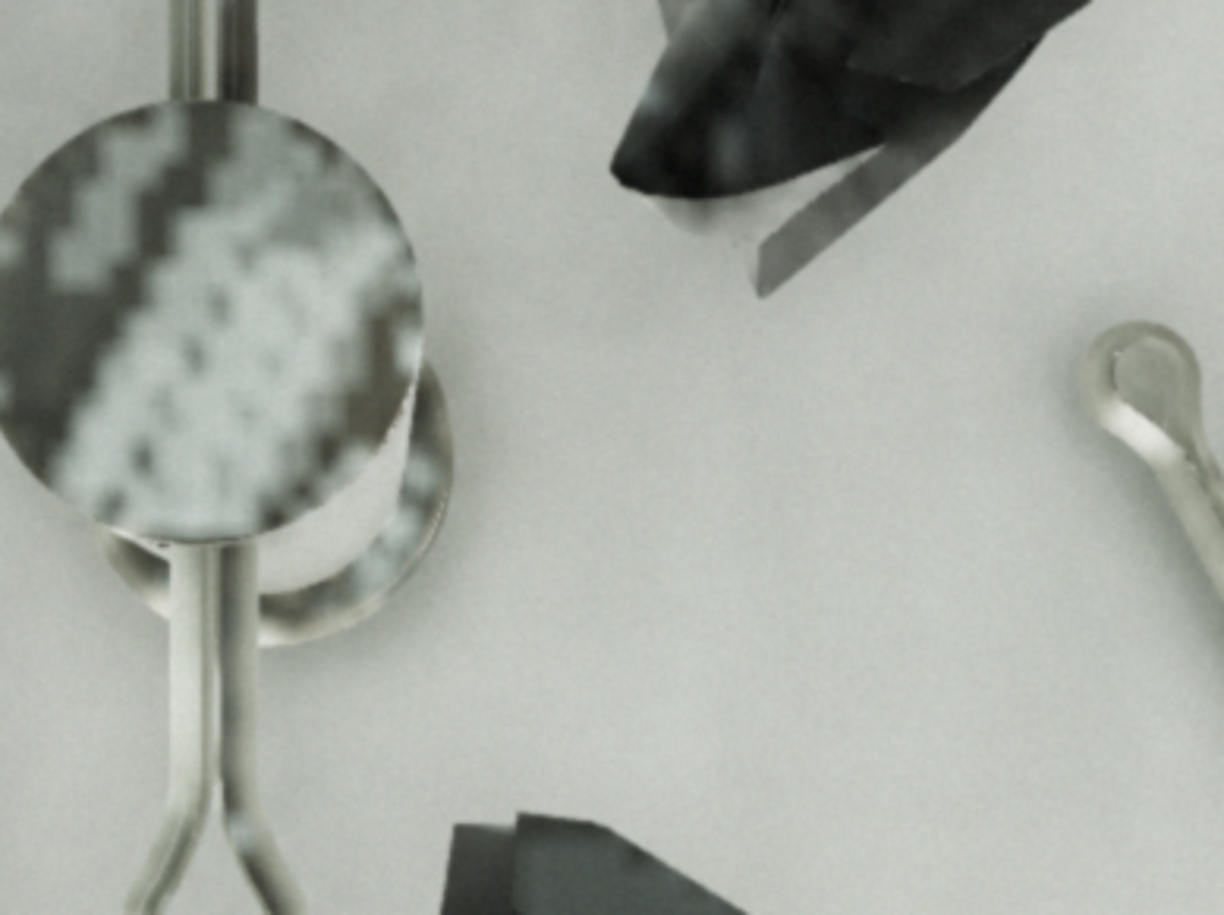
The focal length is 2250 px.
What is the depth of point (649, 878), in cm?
8.0
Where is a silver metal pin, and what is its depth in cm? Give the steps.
Pixel: (180, 382)
Opposite edges: (69, 505), (399, 223)
Size in pixels = sqrt((399 - 69)^2 + (505 - 223)^2) = 434 px
Physical size: about 1.9 cm
Depth = focal length * physical size / size in pixels = 2250 * 1.9 / 434 = 9.9 cm
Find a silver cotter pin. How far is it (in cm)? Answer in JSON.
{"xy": [209, 718], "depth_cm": 10.0}
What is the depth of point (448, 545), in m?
0.161
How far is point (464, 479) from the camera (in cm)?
16.2
